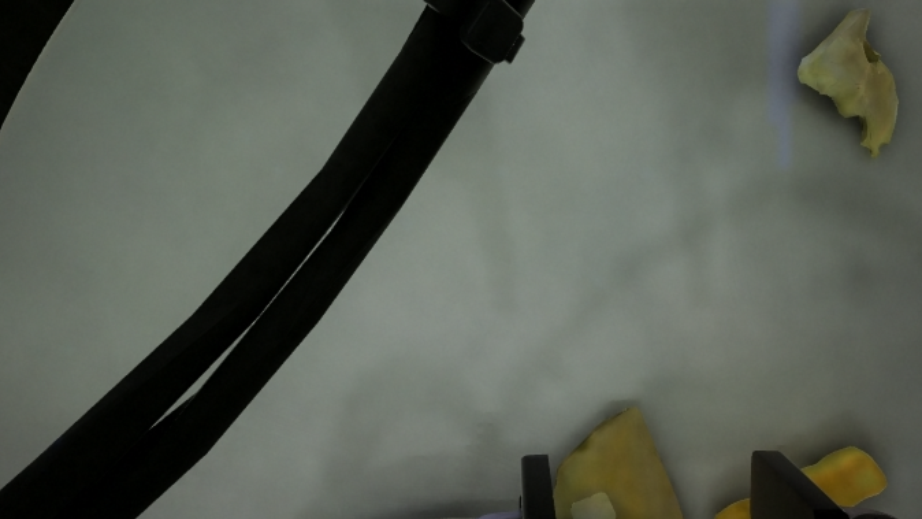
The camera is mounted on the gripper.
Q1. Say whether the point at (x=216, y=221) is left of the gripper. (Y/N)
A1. Y

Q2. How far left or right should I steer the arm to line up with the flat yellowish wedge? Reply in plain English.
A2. It comes to 0.3 in left.

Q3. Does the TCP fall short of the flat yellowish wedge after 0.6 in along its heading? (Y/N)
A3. Y

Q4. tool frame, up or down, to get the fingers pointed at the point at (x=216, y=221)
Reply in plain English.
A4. In gripper coordinates, the vertical direction toward the point at (x=216, y=221) is up.

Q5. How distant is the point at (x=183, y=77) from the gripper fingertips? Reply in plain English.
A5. It measures 7.2 in.

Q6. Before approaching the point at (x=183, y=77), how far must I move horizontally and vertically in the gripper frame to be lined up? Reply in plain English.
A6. To center the point at (x=183, y=77) on the tool axis, the gripper moves 5.5 in left and 4.5 in up.

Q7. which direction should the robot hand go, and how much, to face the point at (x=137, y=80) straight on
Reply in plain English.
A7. The offset is 6.0 in left and 4.4 in up.

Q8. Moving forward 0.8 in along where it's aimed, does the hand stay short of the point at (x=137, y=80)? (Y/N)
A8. Y

